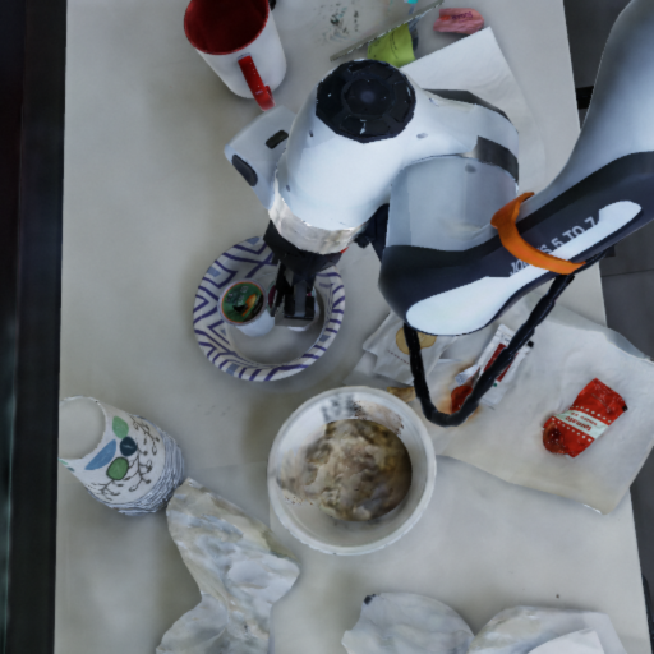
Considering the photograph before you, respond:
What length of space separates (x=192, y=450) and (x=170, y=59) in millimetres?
447

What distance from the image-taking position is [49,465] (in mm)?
637

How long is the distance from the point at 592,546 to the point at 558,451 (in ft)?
0.292

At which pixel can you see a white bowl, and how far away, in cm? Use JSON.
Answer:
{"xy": [422, 454], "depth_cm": 118.6}

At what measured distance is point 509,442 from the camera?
1208mm

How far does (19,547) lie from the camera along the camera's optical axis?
0.595 m

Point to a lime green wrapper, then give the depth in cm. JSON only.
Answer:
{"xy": [404, 46], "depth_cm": 136.0}

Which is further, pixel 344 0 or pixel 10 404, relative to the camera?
pixel 344 0

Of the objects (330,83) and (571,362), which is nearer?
(330,83)

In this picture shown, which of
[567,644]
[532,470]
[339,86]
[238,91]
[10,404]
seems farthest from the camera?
[238,91]

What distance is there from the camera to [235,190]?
1.378m

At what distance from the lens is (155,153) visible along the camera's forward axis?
55.80 inches

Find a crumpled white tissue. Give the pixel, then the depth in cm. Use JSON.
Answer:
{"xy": [253, 563], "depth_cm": 121.6}

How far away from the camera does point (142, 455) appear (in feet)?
3.931

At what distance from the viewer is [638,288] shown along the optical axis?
2.145 metres

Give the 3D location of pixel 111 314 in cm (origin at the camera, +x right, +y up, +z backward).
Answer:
(-22.1, 1.2, -136.3)

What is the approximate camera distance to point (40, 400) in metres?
0.637

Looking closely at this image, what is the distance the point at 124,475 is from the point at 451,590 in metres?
0.310

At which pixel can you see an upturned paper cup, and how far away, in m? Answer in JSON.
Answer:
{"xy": [98, 446], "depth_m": 1.135}

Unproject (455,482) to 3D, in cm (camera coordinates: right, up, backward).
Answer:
(11.8, -14.2, -121.7)

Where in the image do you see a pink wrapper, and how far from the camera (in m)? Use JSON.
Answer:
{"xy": [464, 18], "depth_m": 1.372}

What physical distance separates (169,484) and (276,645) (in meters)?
0.181
